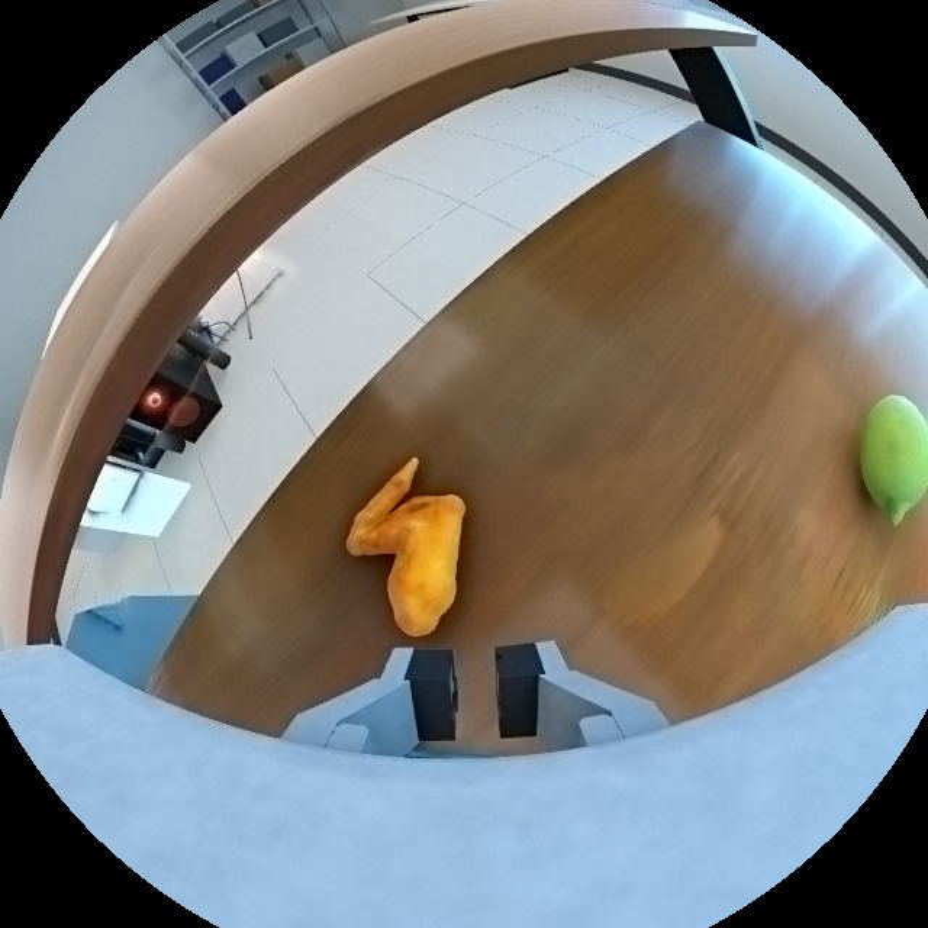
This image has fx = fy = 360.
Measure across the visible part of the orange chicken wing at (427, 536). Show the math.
Physical size ≈ 4.3 cm
Edge pixels: (388, 579), (462, 500)
Size in pixels = sqrt((462 - 388)^2 + (579 - 500)^2) = 108 px
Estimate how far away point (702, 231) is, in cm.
15.9
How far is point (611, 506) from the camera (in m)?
0.14
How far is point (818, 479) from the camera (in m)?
0.12
